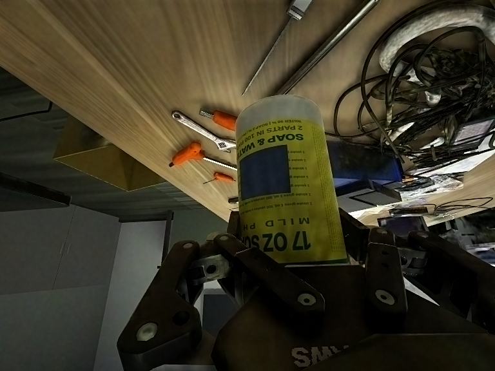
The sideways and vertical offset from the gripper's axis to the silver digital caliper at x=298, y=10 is 2.2 centimetres right and 17.3 centimetres up.
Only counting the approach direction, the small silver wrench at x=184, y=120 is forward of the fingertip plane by 21.5 centimetres.
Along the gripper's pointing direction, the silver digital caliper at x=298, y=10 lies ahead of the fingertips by 8.1 centimetres.
